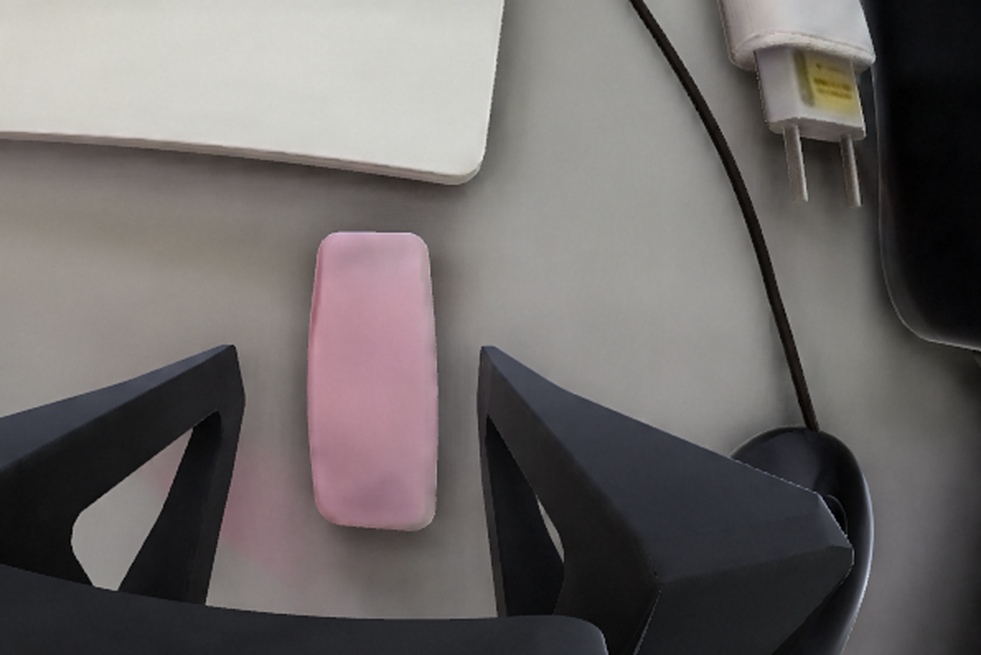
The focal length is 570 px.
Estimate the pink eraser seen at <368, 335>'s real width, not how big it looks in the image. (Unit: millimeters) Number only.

26

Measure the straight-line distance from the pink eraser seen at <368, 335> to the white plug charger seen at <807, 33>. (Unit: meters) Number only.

0.126

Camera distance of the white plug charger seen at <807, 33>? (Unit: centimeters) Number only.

10.6

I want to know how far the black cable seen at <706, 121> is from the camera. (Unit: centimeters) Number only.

12.8

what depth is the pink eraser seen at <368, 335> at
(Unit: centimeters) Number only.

11.1

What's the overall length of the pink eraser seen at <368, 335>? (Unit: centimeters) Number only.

5.9

